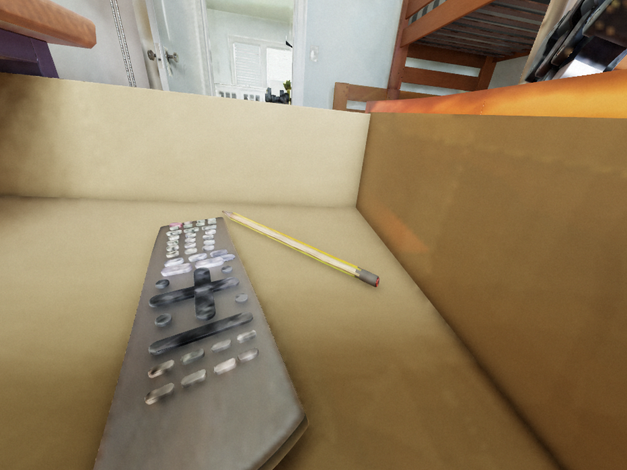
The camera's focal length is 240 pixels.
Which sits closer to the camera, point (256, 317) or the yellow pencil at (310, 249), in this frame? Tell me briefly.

Of the yellow pencil at (310, 249) and point (256, 317), the one nearer the lens is point (256, 317).

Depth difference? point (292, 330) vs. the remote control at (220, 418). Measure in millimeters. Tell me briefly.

The extra depth of point (292, 330) over the remote control at (220, 418) is 61 millimetres.

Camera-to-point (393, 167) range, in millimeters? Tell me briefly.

From where the picture was taken, point (393, 167) is about 207 millimetres away.

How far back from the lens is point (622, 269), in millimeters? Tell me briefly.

The camera sees point (622, 269) at a depth of 66 millimetres.

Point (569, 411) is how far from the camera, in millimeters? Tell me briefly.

Measured from the camera, point (569, 411) is 78 millimetres away.

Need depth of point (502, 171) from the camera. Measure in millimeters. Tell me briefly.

The distance between the lens and point (502, 171) is 104 millimetres.

